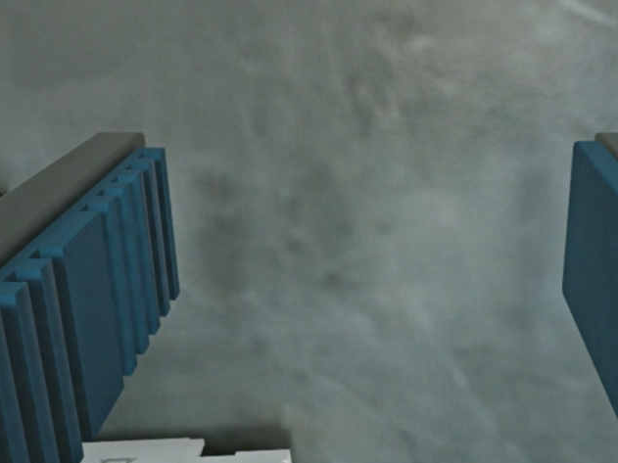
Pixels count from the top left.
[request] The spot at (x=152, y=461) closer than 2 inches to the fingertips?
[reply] no
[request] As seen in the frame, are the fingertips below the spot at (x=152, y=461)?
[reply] no
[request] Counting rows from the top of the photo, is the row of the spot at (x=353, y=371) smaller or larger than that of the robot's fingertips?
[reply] larger
